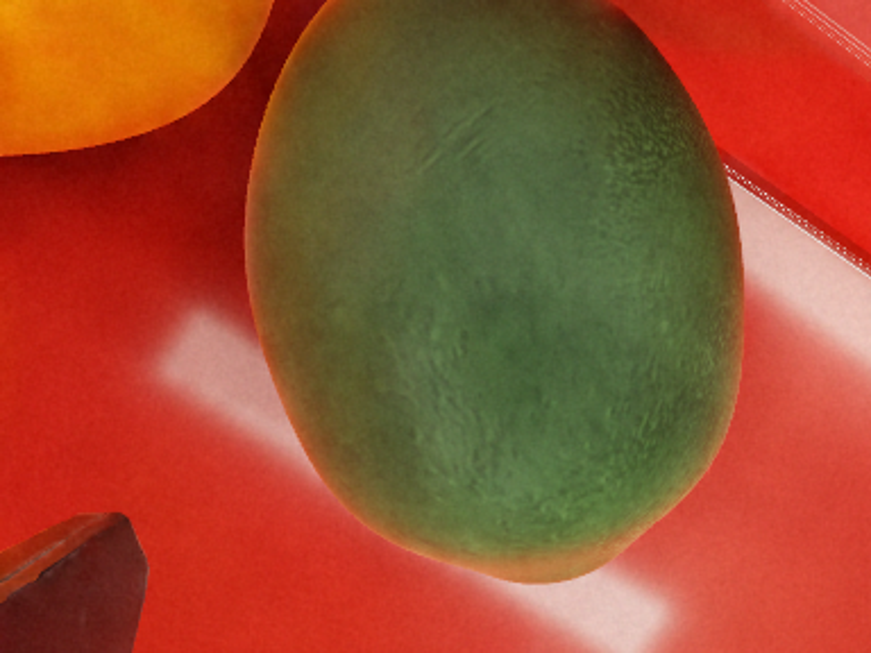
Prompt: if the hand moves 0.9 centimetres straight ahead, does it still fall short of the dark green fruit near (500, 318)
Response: Yes

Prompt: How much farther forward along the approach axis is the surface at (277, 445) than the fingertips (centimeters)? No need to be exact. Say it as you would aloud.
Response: Five centimetres

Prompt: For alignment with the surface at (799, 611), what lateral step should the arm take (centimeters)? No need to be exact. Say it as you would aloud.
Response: Right by five centimetres

